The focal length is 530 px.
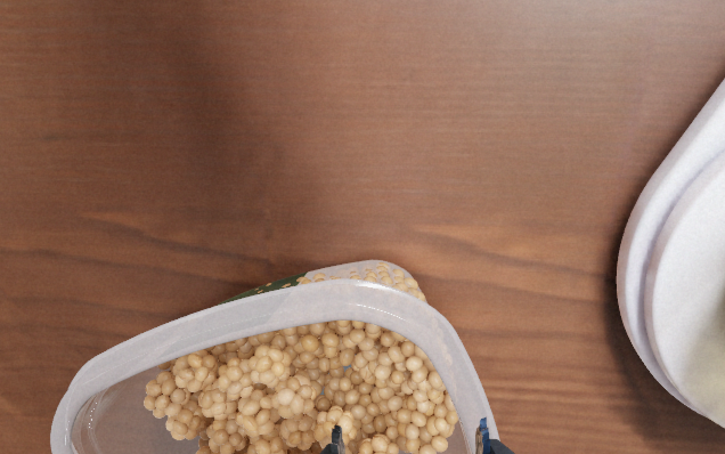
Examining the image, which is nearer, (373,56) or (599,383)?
(373,56)

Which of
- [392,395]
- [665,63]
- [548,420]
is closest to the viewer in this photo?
[665,63]

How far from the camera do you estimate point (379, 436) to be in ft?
0.742

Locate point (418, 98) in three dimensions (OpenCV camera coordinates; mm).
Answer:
(24, -54, 219)

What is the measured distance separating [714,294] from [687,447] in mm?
112

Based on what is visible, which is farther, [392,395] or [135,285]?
[135,285]

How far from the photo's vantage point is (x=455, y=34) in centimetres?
21.0

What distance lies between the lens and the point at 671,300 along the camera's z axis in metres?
0.194

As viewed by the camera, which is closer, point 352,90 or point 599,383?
point 352,90

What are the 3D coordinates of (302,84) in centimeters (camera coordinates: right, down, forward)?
(-2.5, -6.0, 22.3)

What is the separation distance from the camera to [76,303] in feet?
0.892

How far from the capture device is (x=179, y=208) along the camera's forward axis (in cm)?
24.8

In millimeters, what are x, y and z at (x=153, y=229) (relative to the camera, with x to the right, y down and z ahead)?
(-99, 1, 254)

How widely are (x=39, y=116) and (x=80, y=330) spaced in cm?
10.8

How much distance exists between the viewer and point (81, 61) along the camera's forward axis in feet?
0.760

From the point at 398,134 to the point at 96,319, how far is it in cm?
18.0

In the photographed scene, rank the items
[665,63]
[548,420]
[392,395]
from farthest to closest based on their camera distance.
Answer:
1. [548,420]
2. [392,395]
3. [665,63]

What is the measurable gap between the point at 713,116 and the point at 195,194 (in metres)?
0.214

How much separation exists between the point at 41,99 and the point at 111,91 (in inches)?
1.30

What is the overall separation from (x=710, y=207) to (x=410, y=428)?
0.471ft

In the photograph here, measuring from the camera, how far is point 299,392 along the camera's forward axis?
22.3 cm

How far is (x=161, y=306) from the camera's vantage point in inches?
10.50

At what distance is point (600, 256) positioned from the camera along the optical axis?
23.1 centimetres
